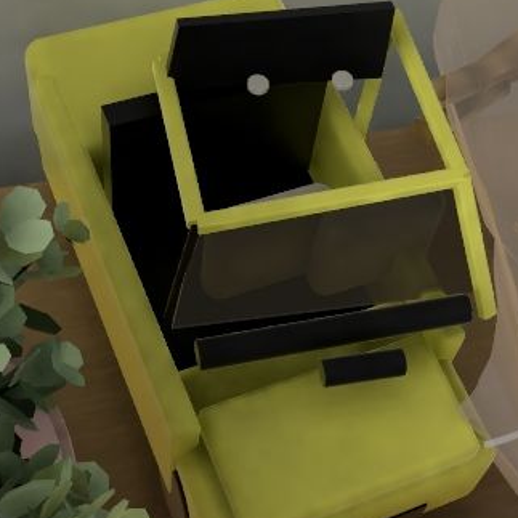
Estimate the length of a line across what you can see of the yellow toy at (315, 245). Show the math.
Actual size ~ 12.0 cm
Edge pixels: (104, 326), (471, 186)
Size in pixels = sqrt((471 - 104)**2 + (326 - 186)**2) = 393 px
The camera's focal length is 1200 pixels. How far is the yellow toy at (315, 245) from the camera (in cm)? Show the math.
Depth = focal length * actual size / size in pixels = 1200 * 12.0 / 393 = 36.6 cm
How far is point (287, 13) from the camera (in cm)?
34.4
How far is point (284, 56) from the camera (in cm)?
35.1
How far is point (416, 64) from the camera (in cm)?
36.5
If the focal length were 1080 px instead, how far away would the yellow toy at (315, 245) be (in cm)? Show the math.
Depth = focal length * actual size / size in pixels = 1080 * 12.0 / 393 = 33.0 cm
